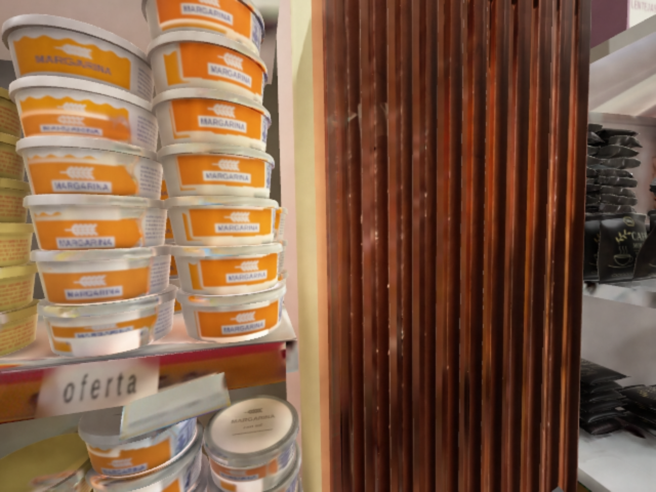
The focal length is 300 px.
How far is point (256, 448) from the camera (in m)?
0.334
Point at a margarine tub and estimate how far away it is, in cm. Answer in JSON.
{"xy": [242, 456], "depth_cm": 32.2}
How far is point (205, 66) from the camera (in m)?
0.272
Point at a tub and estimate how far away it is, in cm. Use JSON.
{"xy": [216, 163], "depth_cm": 27.9}
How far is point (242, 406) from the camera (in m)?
0.408
